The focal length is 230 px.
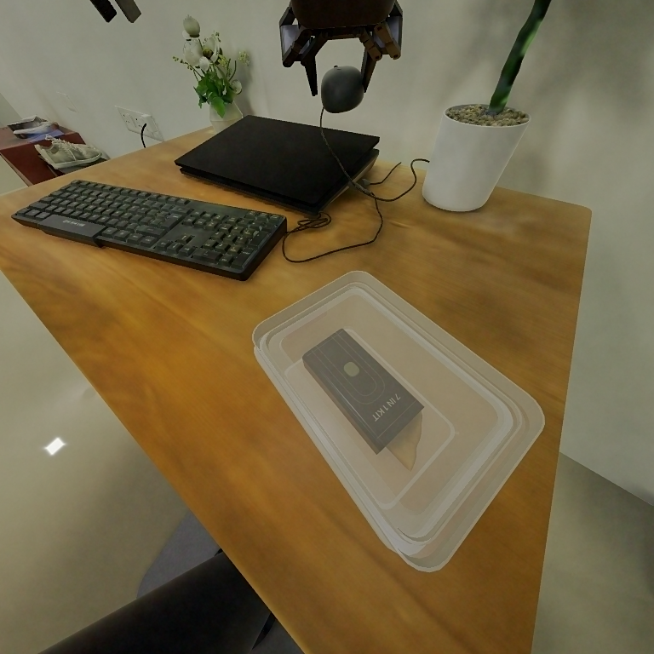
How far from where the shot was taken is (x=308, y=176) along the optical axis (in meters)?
0.380

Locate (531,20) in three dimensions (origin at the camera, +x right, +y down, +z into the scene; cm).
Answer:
(21.6, -32.3, 24.3)

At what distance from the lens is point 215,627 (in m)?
0.318

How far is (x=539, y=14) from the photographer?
238 millimetres

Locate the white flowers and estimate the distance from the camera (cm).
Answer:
[219, 118], 58.8 cm

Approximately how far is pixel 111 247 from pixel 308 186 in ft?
0.998

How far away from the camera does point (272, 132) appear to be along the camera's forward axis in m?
0.477

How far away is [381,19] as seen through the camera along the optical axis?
197 mm

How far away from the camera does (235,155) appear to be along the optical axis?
0.441m

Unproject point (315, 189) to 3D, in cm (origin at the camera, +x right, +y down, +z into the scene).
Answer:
(-1.8, -21.5, 36.0)

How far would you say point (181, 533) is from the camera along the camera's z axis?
665mm

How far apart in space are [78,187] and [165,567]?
925 mm

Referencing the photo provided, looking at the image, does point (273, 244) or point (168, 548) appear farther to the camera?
point (168, 548)

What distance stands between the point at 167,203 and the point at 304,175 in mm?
224

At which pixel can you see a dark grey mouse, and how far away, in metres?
(338, 81), 0.282 metres

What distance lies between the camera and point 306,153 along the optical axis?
0.420 m

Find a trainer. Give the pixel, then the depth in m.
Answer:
(63, 153), 1.307 m

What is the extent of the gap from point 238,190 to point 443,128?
13.06 inches

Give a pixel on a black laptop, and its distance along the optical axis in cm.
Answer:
[295,165], 40.2 cm

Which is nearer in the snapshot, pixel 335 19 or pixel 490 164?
pixel 335 19

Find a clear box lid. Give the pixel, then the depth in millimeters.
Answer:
(340, 351), 163 millimeters

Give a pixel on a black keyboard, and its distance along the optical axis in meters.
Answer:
(171, 237), 0.320 meters

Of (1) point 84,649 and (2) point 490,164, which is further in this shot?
(2) point 490,164
